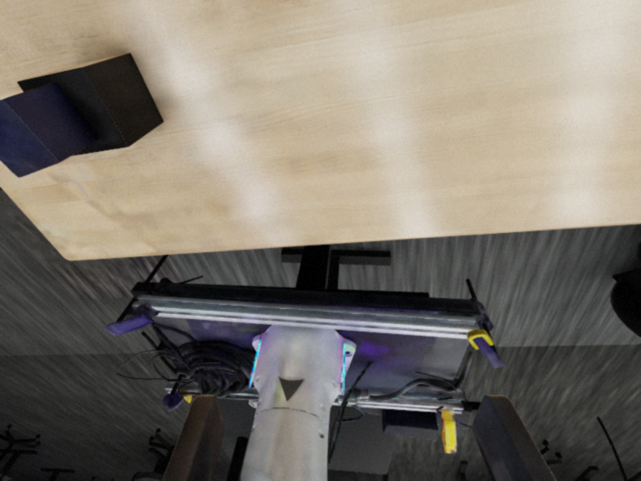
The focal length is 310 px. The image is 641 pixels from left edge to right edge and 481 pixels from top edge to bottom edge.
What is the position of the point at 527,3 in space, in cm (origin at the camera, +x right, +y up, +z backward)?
(16.5, 18.8, -24.9)

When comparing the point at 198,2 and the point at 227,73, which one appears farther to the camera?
the point at 227,73

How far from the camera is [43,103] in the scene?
0.242 metres

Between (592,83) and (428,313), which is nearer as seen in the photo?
(592,83)

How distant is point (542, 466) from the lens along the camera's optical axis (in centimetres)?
8.0

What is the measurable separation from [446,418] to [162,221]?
623 mm

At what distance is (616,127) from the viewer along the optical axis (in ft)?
0.986

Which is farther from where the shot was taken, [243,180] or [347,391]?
[347,391]

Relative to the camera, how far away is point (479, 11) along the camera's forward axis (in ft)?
0.837

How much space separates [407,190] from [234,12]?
24.3 cm

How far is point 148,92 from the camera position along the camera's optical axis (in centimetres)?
31.8

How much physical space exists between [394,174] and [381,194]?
0.099 feet

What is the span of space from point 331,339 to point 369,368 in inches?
5.57

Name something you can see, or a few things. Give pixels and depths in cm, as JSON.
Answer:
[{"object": "black block", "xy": [100, 92], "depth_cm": 26.1}, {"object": "dark blue block", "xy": [29, 140], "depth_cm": 23.6}]

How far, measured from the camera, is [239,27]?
0.911 feet

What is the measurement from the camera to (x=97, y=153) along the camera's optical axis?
371 mm

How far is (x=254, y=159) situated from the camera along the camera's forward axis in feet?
1.171

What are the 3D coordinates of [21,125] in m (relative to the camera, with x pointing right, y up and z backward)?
(-0.218, 0.084, -0.229)
